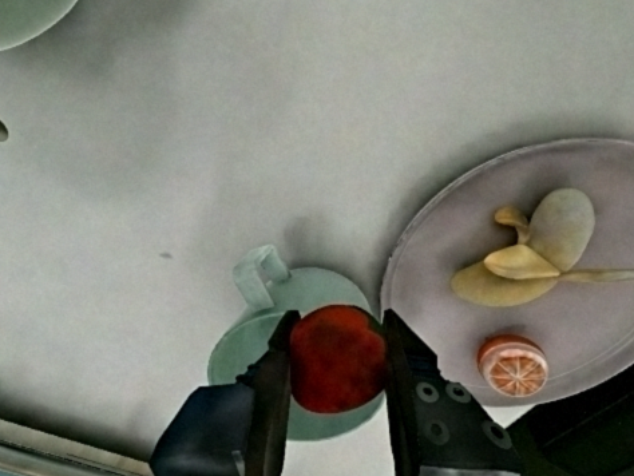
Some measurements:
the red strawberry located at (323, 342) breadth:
3.5cm
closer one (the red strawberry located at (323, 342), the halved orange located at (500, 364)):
the red strawberry
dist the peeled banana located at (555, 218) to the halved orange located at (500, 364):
13.4cm
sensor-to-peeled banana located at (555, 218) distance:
20.1cm
